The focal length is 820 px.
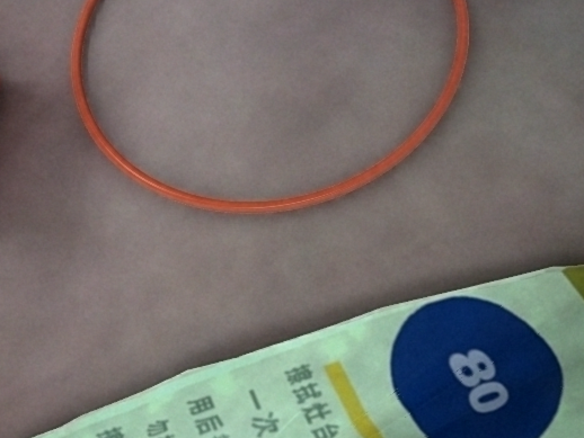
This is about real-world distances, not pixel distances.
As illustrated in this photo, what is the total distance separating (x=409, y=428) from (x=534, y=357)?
0.041 meters

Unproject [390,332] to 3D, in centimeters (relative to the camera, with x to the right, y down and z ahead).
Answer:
(2.6, 3.0, 21.7)

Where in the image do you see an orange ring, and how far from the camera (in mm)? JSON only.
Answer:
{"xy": [342, 187], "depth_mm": 267}

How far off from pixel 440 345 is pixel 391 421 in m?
0.024

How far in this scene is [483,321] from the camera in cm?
22.0

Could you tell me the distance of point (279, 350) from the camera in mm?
215

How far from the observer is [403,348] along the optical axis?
21.6 centimetres

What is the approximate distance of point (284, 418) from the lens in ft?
0.692

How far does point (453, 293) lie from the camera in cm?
22.1

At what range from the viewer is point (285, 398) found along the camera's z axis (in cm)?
21.2

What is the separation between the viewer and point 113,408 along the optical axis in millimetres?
213

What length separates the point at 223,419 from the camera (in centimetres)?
21.0

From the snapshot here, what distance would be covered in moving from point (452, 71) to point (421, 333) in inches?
4.15

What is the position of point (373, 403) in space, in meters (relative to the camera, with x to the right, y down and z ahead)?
(0.021, 0.048, 0.213)

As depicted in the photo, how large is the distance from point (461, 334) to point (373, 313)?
2.4 centimetres
